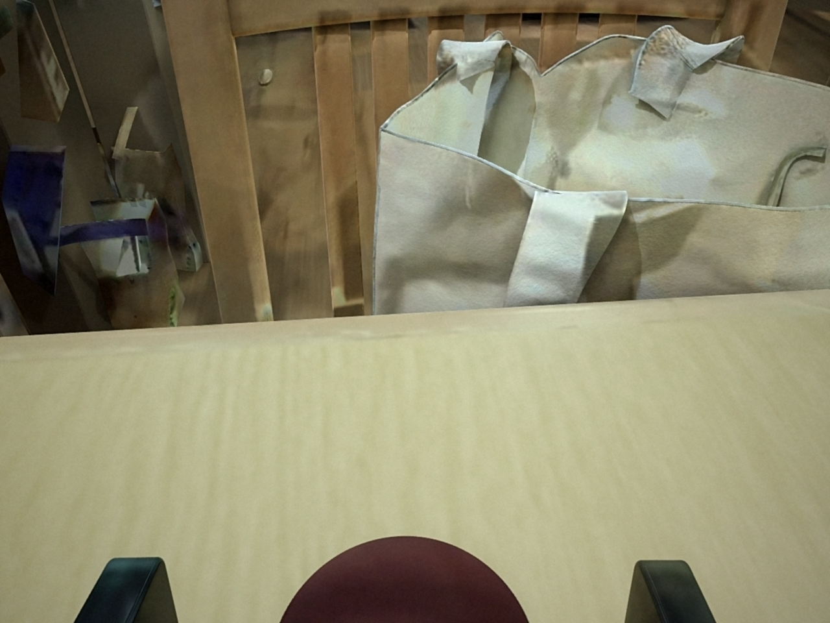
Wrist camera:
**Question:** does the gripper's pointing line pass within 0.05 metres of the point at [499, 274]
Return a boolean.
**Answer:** false

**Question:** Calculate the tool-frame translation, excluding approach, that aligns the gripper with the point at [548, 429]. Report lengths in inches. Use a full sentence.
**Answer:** Aligning the claw with the point at [548, 429] in the end effector's frame takes 2.1 inches right and 2.4 inches down.

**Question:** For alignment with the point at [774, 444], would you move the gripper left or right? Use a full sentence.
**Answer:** Measured against the claw, the point at [774, 444] lies right.

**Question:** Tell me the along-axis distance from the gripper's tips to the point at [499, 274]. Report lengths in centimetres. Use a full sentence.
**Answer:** Measured along the approach axis, the fingertips are short of the point at [499, 274] by 26.4 centimetres.

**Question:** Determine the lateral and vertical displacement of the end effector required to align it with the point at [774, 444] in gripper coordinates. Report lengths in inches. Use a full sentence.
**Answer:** The alignment correction needed for the point at [774, 444] in the gripper's frame is 5.3 inches right and 2.5 inches down.

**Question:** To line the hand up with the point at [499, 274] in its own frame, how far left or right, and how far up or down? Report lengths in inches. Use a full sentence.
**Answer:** Aligning the claw with the point at [499, 274] in gripper coordinates takes 2.0 inches right and 2.0 inches down.

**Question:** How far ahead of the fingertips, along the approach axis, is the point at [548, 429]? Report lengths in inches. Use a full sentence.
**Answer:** The along-axis distance from the fingertips to the point at [548, 429] works out to 5.1 inches.

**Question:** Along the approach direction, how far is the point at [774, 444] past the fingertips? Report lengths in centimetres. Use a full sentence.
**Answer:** Moving straight along its axis, the tool tip reaches the level of the point at [774, 444] after 12.2 centimetres.

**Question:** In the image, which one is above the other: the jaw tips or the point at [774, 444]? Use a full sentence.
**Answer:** The point at [774, 444] appears above the jaw tips in the image.

